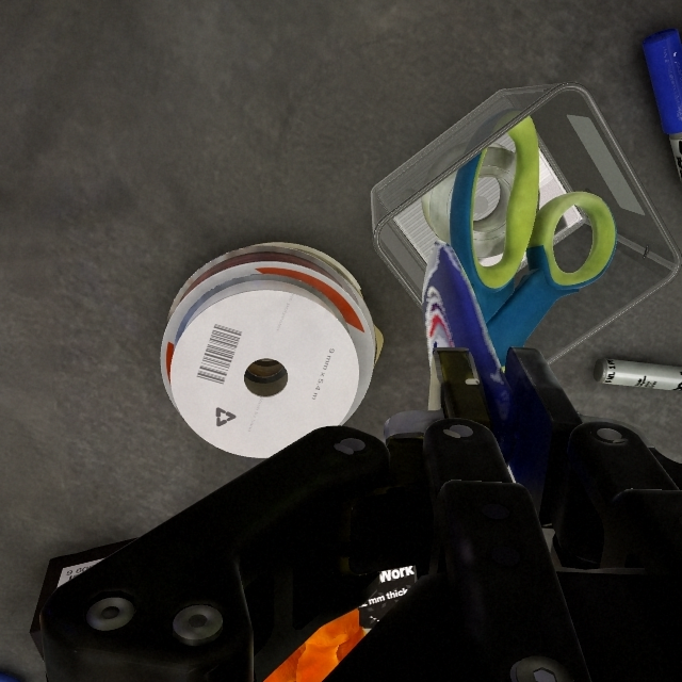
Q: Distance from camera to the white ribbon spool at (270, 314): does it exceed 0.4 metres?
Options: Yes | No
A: No
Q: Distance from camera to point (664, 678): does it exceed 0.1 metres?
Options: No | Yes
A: No
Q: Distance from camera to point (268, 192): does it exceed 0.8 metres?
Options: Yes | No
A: No
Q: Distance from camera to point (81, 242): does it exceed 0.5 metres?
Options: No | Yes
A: No
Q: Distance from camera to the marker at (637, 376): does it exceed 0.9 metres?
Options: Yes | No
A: No
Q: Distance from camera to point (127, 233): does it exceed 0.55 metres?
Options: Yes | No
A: No
